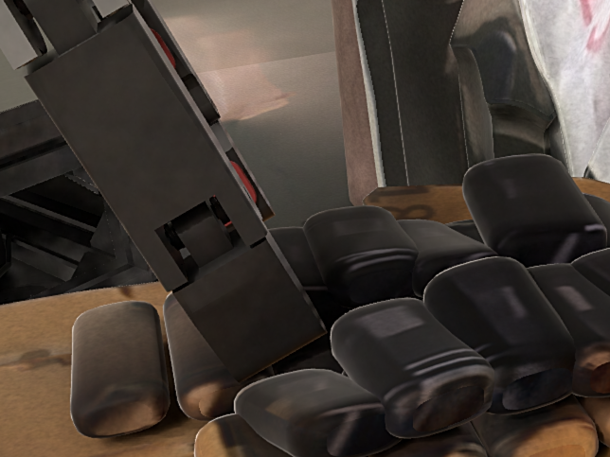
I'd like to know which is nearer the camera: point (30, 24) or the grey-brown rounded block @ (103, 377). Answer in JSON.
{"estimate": "point (30, 24)"}
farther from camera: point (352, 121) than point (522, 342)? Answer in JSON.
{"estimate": true}
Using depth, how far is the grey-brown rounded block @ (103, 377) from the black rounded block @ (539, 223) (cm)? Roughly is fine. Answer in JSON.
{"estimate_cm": 18}
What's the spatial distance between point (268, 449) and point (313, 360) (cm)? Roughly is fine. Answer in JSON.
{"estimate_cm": 6}
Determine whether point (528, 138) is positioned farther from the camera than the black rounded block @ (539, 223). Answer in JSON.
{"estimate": true}
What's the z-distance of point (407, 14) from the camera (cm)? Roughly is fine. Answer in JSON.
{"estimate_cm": 89}
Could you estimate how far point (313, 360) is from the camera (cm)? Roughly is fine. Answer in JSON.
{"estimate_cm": 44}
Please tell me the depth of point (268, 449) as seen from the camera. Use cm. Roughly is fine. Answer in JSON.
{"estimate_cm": 40}
